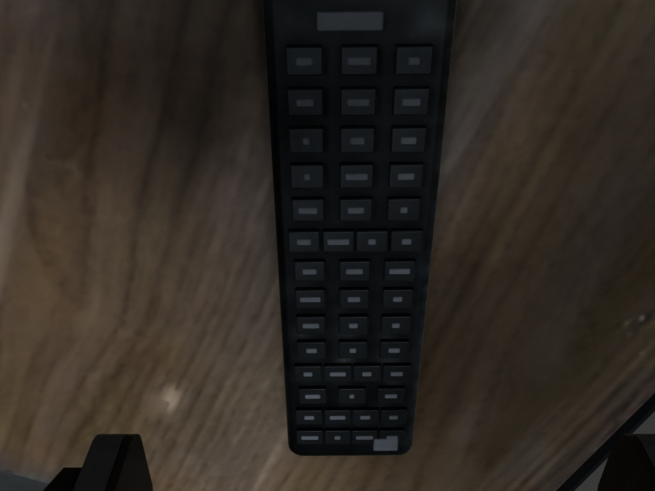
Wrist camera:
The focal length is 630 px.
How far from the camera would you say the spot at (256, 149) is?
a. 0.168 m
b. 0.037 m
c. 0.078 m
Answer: a
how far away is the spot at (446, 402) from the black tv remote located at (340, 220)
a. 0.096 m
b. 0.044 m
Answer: a
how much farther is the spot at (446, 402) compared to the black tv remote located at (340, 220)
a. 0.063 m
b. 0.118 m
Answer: a
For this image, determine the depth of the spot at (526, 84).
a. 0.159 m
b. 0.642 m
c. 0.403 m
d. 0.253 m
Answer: a
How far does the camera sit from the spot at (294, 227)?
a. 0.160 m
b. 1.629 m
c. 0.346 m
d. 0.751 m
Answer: a
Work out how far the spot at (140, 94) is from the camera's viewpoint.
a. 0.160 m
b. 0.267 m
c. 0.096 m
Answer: a
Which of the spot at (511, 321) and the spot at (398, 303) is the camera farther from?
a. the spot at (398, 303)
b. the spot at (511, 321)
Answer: b
